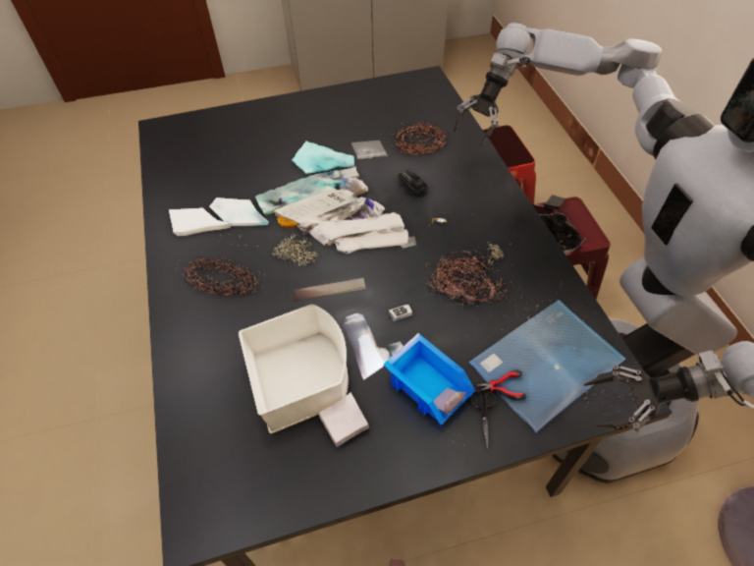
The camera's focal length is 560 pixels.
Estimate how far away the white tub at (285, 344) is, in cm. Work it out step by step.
Actual size ≈ 26.1 cm
Opposite edges: (279, 316), (315, 415)
Size in the image = √((315 - 279)² + (415 - 316)²) = 105 px
Distance from the camera = focal length · actual size / size in the image = 560 · 26.1 / 105 = 139.2 cm
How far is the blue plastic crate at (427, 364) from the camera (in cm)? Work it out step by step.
Actual size ≈ 13.3 cm
Opposite edges: (410, 396), (449, 357)
Size in the image = √((449 - 410)² + (396 - 357)²) = 55 px
Distance from the camera = focal length · actual size / size in the image = 560 · 13.3 / 55 = 135.4 cm
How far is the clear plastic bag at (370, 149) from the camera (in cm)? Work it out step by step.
Actual size ≈ 10.4 cm
Opposite edges: (354, 151), (383, 148)
Size in the image = √((383 - 354)² + (151 - 148)²) = 29 px
Distance from the camera = focal length · actual size / size in the image = 560 · 10.4 / 29 = 200.8 cm
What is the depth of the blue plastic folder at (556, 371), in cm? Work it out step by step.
Actual size ≈ 23.7 cm
Opposite edges: (518, 326), (578, 397)
Size in the image = √((578 - 518)² + (397 - 326)²) = 93 px
Distance from the camera = focal length · actual size / size in the image = 560 · 23.7 / 93 = 142.7 cm
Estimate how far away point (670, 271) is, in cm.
134.5
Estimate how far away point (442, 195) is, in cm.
181.6
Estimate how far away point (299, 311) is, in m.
1.40
